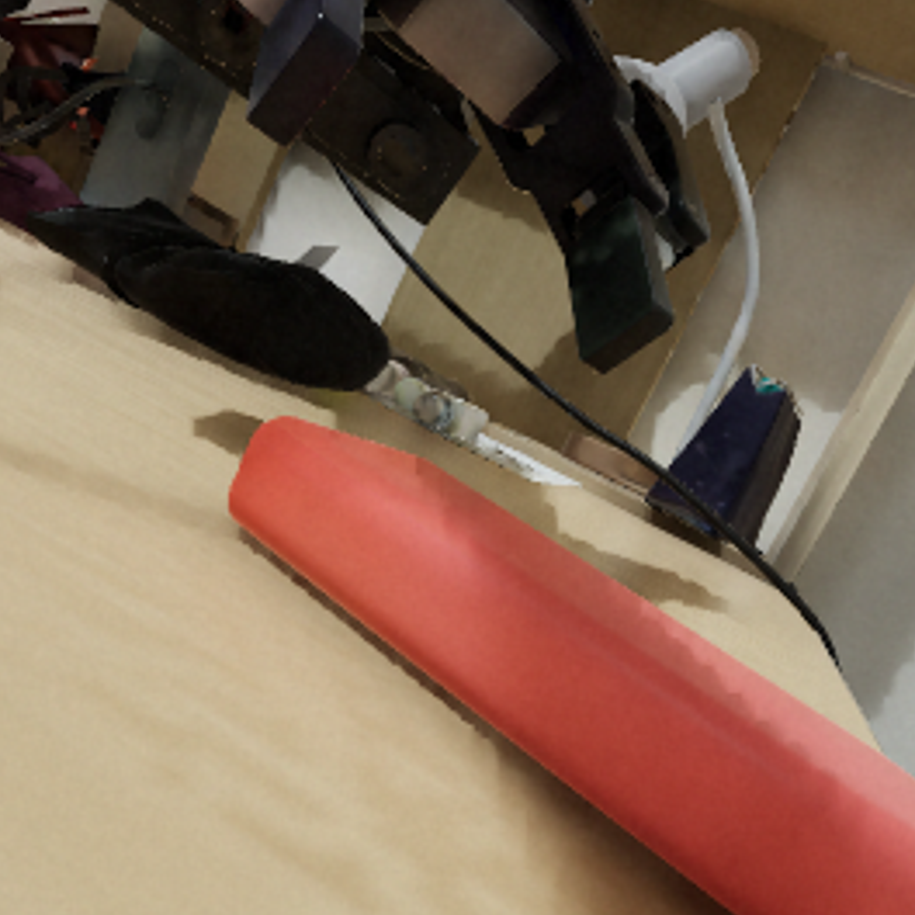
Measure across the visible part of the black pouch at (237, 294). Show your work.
True size: about 14.7 cm
Edge pixels: (38, 242), (384, 333)
Apparent size = sqrt((384 - 38)^2 + (333 - 242)^2) = 358 px
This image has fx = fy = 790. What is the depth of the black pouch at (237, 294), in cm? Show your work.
Depth = focal length * true size / apparent size = 790 * 14.7 / 358 = 32.4 cm
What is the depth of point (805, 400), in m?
0.79
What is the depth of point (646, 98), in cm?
21.6
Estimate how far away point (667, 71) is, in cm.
63.2
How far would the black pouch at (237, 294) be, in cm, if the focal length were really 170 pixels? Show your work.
Depth = focal length * true size / apparent size = 170 * 14.7 / 358 = 7.0 cm
